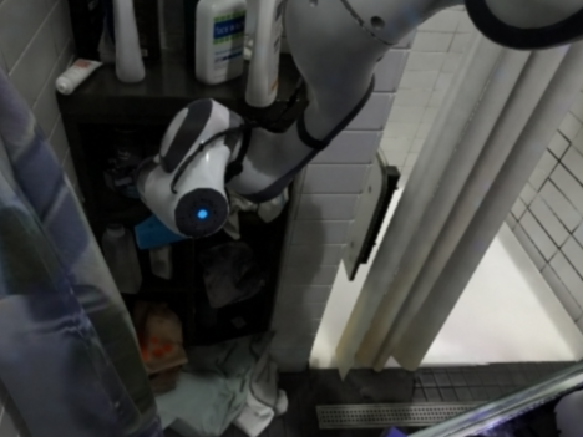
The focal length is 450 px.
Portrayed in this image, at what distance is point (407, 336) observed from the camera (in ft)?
4.620

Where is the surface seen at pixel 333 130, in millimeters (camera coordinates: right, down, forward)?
(46, -103, 554)

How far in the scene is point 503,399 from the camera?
0.596 meters

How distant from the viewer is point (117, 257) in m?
0.999

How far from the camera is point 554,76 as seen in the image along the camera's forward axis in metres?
0.857

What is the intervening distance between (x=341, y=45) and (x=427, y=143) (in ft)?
1.893

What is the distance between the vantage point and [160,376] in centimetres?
114.4

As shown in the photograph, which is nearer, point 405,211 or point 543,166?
point 405,211

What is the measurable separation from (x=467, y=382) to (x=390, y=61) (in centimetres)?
115.1

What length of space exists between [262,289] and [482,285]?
3.524ft

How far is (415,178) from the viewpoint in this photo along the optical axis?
1.002m

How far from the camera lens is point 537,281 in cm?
184.8

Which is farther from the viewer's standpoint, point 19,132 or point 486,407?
point 486,407

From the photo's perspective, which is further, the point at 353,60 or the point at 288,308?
the point at 288,308

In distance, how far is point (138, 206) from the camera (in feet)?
3.239

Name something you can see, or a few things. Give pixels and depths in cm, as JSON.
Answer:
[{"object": "white pump bottle", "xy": [231, 15], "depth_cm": 78.0}, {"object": "pale cloth", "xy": [199, 386], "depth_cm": 120.8}]

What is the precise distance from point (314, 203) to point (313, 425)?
0.739m

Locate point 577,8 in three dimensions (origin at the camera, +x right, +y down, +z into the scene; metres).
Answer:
(0.170, -0.126, 0.307)
